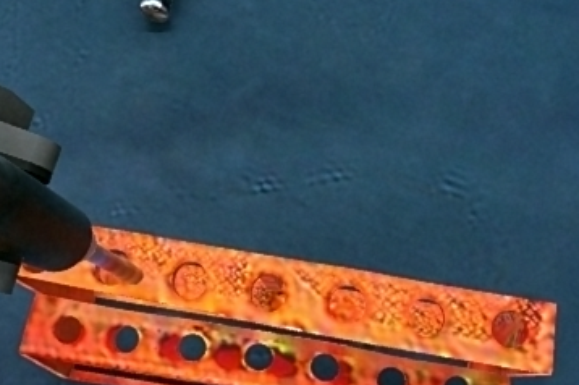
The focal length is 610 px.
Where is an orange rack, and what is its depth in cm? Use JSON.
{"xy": [405, 324], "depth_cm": 19.0}
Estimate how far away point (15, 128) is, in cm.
10.4
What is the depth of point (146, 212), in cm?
29.4
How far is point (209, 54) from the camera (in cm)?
31.6
